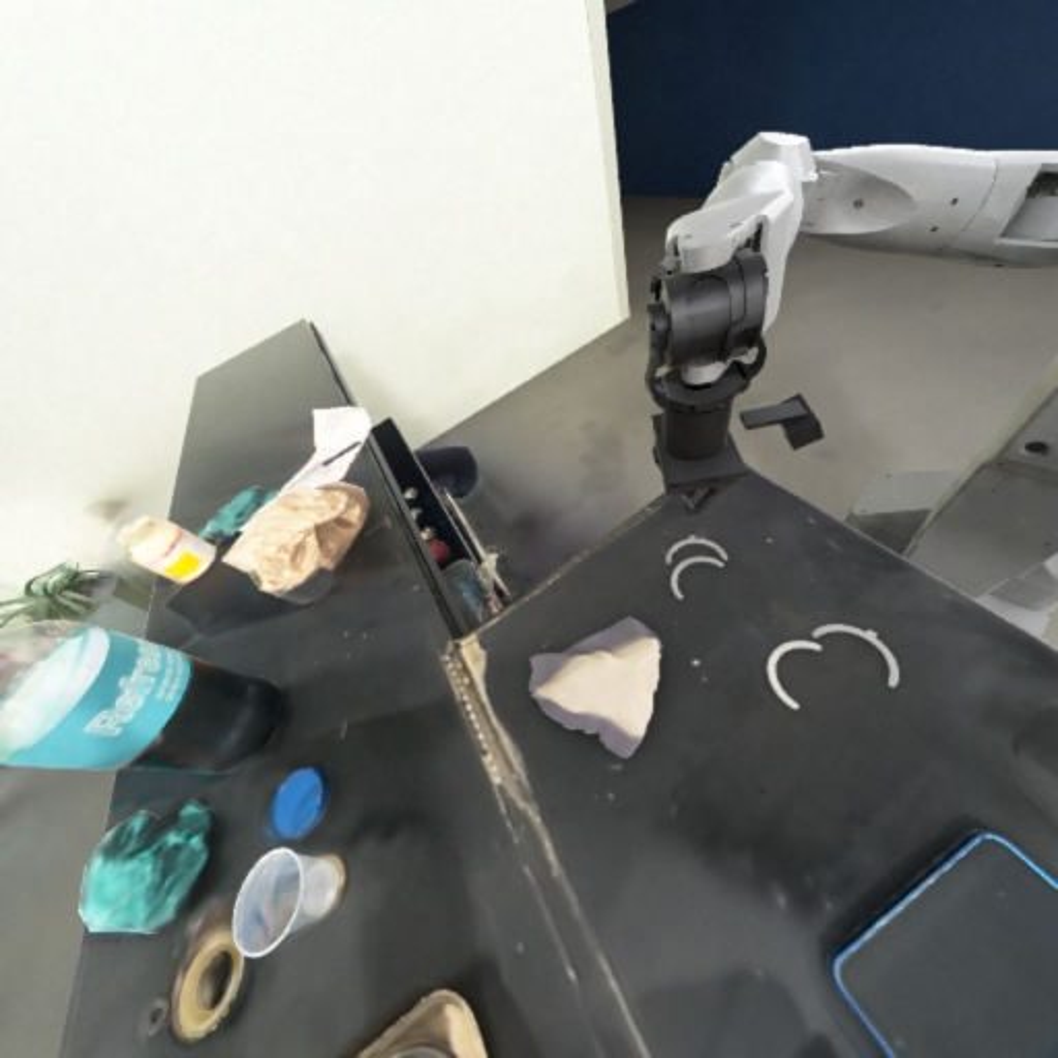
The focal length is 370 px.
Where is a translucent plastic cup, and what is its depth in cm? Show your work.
Position in the image: (286, 895)
Endpoints: (256, 864), (301, 927)
Apparent span = √((301 − 256)² + (927 − 864)²) = 77 px
Real span ≈ 6.8 cm
Depth = focal length × real span ÷ apparent span = 370 × 6.8 ÷ 77 = 32.7 cm
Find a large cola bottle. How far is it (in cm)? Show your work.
Position in the image: (102, 678)
Endpoints: (136, 768), (141, 638)
Apparent span = √((141 − 136)² + (768 − 638)²) = 130 px
Real span ≈ 12.6 cm
Depth = focal length × real span ÷ apparent span = 370 × 12.6 ÷ 130 = 35.9 cm
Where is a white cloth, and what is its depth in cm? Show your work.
Position in the image: (625, 668)
Endpoints: (570, 729), (630, 618)
Apparent span = √((630 − 570)² + (729 − 618)²) = 126 px
Real span ≈ 13.9 cm
Depth = focal length × real span ÷ apparent span = 370 × 13.9 ÷ 126 = 40.8 cm
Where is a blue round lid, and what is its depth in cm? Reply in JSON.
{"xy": [296, 792], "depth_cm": 42.3}
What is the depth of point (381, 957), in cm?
33.1
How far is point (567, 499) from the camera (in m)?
2.069
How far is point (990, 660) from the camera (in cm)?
33.2
